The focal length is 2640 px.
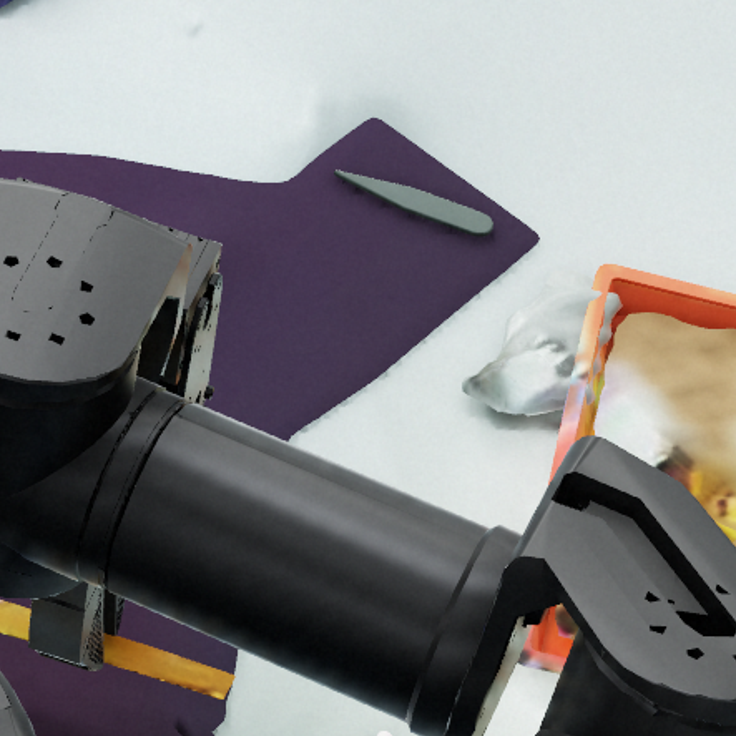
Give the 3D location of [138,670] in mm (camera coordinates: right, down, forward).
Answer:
(-107, 140, 1221)

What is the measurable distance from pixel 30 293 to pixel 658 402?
56.2 cm

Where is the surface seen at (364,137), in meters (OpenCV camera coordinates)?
(-0.002, -0.131, 1.505)

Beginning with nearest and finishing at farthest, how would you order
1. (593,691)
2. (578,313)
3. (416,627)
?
(593,691)
(416,627)
(578,313)

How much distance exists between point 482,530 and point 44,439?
15.6 cm

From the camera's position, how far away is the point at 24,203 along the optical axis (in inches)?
36.88

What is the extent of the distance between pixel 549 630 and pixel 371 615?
1.436 feet

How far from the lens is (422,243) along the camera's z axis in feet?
4.800

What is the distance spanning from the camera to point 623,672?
2.704ft

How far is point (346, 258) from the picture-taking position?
4.765ft

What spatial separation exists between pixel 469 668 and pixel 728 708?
0.107m

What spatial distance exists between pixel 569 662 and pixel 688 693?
0.054 metres

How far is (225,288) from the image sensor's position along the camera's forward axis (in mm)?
1431

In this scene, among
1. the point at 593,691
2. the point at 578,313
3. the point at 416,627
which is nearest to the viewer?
the point at 593,691

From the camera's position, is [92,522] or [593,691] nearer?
[593,691]

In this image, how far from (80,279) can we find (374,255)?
0.552 metres

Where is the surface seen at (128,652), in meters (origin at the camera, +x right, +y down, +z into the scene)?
(-0.112, 0.132, 1.226)

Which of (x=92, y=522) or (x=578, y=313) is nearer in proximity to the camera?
(x=92, y=522)

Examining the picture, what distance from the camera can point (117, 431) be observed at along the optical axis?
0.919 meters

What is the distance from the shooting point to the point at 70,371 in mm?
887

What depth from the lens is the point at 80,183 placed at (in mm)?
1467

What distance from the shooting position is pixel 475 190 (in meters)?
1.490
